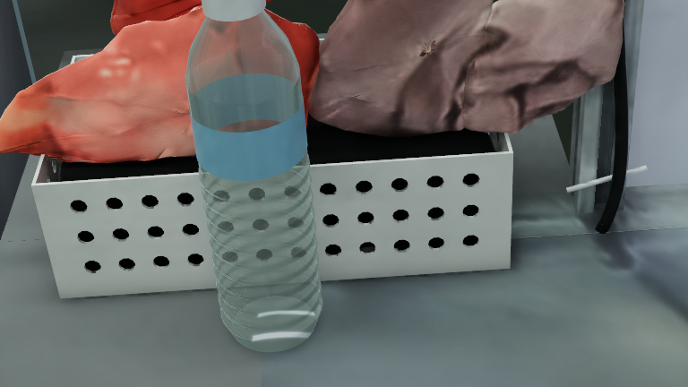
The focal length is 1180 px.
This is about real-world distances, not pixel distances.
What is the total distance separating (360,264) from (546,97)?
14.6cm

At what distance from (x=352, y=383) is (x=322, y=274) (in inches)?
3.43

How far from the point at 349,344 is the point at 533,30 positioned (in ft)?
0.647

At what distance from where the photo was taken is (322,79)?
65.1 cm

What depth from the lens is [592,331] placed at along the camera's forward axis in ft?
2.128

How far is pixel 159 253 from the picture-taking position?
0.681m

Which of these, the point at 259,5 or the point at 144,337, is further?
the point at 144,337

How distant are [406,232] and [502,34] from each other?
5.05 inches

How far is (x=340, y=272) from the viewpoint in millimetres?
693

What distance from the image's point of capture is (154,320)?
0.678 meters

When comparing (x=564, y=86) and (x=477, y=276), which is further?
(x=477, y=276)

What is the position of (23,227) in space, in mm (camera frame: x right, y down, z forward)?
(-207, 22, 760)

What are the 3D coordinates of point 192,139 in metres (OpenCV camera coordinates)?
(-0.084, -0.030, 0.654)

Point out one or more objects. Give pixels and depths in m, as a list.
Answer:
- white basket (377, 232): 0.677 m
- water bottle (272, 169): 0.577 m

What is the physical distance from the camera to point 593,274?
0.688 m

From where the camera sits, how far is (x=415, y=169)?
65.3cm

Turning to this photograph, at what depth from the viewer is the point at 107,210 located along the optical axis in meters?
0.661

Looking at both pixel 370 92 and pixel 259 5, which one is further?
pixel 370 92
